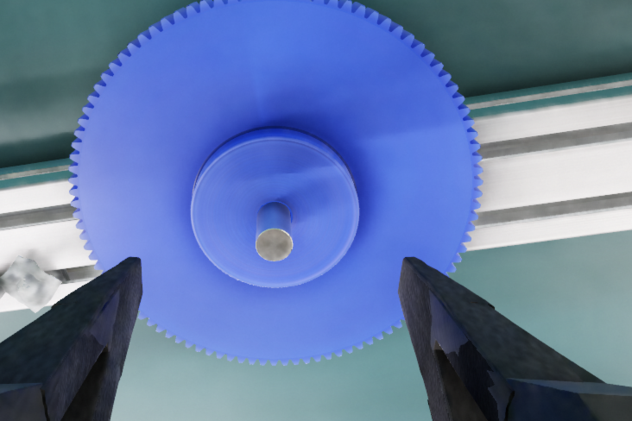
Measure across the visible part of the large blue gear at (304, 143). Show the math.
Physical size: about 15.0 cm
Endpoints: (138, 316), (411, 33)
Size in the image = sqrt((411 - 138)^2 + (316 - 33)^2) = 393 px
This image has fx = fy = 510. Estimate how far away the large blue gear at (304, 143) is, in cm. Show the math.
Distance = focal length * physical size / size in the image = 510 * 15.0 / 393 = 19.5 cm
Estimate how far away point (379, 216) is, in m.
0.193
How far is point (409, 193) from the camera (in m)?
0.189
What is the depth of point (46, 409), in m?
0.090
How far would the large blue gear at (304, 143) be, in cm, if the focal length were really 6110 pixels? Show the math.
Distance = focal length * physical size / size in the image = 6110 * 15.0 / 393 = 233.2 cm
